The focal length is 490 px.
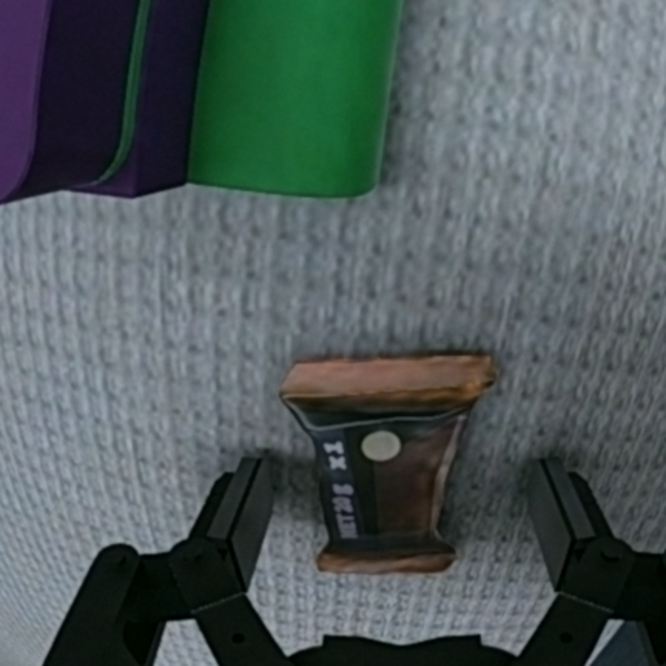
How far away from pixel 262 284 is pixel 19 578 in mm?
242

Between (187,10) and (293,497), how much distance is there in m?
0.14

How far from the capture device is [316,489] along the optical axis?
15.2cm

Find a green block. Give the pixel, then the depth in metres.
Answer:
(293, 128), 0.077 metres

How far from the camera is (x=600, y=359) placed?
12.3 centimetres

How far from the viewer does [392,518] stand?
13.7cm

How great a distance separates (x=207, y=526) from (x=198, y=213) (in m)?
0.08

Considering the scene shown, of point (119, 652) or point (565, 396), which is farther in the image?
point (565, 396)

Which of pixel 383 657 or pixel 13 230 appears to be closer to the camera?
pixel 383 657

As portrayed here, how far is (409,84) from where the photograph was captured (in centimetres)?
10.3

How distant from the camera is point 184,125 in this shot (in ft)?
0.24

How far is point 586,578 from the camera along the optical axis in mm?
88

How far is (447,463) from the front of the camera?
128mm

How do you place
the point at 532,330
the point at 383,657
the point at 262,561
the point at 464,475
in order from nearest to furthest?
1. the point at 383,657
2. the point at 532,330
3. the point at 464,475
4. the point at 262,561

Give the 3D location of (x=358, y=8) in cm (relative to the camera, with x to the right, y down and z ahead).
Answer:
(0.3, -5.5, 7.1)

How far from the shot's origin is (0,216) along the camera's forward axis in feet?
0.43

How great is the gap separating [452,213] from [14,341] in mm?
150

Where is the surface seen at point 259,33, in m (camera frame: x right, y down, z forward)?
(-0.014, -0.049, 0.070)
